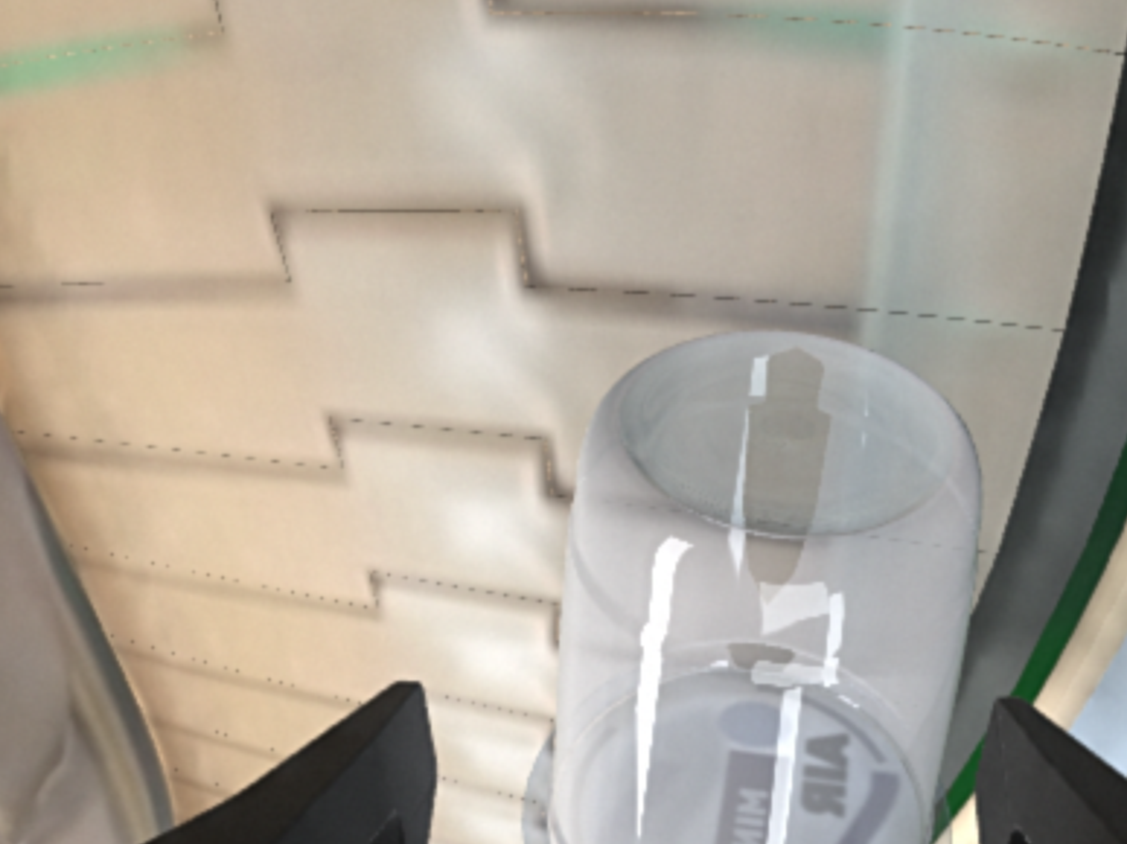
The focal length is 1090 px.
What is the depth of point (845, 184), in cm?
11.9
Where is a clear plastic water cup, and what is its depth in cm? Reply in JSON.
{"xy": [799, 519], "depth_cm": 10.8}
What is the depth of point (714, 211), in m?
0.12
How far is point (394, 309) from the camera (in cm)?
14.1
